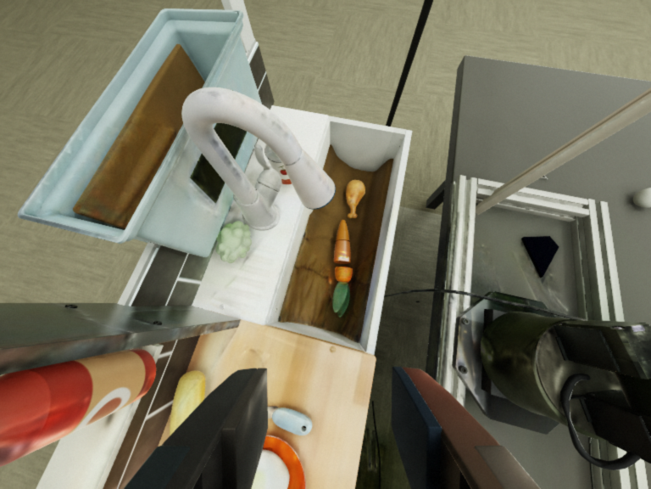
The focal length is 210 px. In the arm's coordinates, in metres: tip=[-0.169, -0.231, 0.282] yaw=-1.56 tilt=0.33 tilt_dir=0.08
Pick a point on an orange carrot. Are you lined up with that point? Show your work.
Orange carrot: at (342, 302)
Spot straight below the gripper: (330, 322)
Error right in the image ~ 0.023 m
Error up in the image ~ 0.037 m
Image right, in the arm's axes = (cos(yaw), sin(yaw)) = (cos(-1.56), sin(-1.56)) = (0.011, -1.000)
Image up, in the arm's axes = (-sin(yaw), cos(yaw)) = (1.000, 0.011)
Move = error right * image right + error up * image up = 0.023 * (0.011, -1.000) + 0.037 * (1.000, 0.011) = (0.037, -0.023) m
Goal = tip + move = (-0.169, -0.231) + (0.037, -0.023) = (-0.132, -0.254) m
Length of the move = sqrt(0.037**2 + (-0.023)**2) = 0.044 m
Lined up (within 0.02 m)? 0.044 >= 0.02, so no
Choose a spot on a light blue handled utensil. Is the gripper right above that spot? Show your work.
Light blue handled utensil: at (281, 420)
Spot straight below the gripper: (330, 322)
Error right in the image ~ -0.058 m
Error up in the image ~ -0.099 m
Image right, in the arm's axes = (cos(yaw), sin(yaw)) = (cos(-1.56), sin(-1.56)) = (0.011, -1.000)
Image up, in the arm's axes = (-sin(yaw), cos(yaw)) = (1.000, 0.011)
Move = error right * image right + error up * image up = -0.058 * (0.011, -1.000) + (-0.099) * (1.000, 0.011) = (-0.100, 0.057) m
Goal = tip + move = (-0.169, -0.231) + (-0.100, 0.057) = (-0.269, -0.174) m
Length of the move = sqrt((-0.100)**2 + 0.057**2) = 0.115 m
Lined up (within 0.02 m)? 0.115 >= 0.02, so no
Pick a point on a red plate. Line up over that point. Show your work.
Red plate: at (287, 452)
Spot straight below the gripper: (330, 322)
Error right in the image ~ -0.050 m
Error up in the image ~ -0.130 m
Image right, in the arm's axes = (cos(yaw), sin(yaw)) = (cos(-1.56), sin(-1.56)) = (0.011, -1.000)
Image up, in the arm's axes = (-sin(yaw), cos(yaw)) = (1.000, 0.011)
Move = error right * image right + error up * image up = -0.050 * (0.011, -1.000) + (-0.130) * (1.000, 0.011) = (-0.131, 0.049) m
Goal = tip + move = (-0.169, -0.231) + (-0.131, 0.049) = (-0.300, -0.182) m
Length of the move = sqrt((-0.131)**2 + 0.049**2) = 0.140 m
Already lined up (within 0.02 m)? 0.140 >= 0.02, so no
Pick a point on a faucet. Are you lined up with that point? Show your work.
Faucet: at (242, 116)
Spot straight below the gripper: (330, 322)
Error right in the image ~ -0.054 m
Error up in the image ~ 0.146 m
Image right, in the arm's axes = (cos(yaw), sin(yaw)) = (cos(-1.56), sin(-1.56)) = (0.011, -1.000)
Image up, in the arm's axes = (-sin(yaw), cos(yaw)) = (1.000, 0.011)
Move = error right * image right + error up * image up = -0.054 * (0.011, -1.000) + 0.146 * (1.000, 0.011) = (0.145, 0.056) m
Goal = tip + move = (-0.169, -0.231) + (0.145, 0.056) = (-0.024, -0.175) m
Length of the move = sqrt(0.145**2 + 0.056**2) = 0.155 m
Lined up (within 0.02 m)? 0.155 >= 0.02, so no
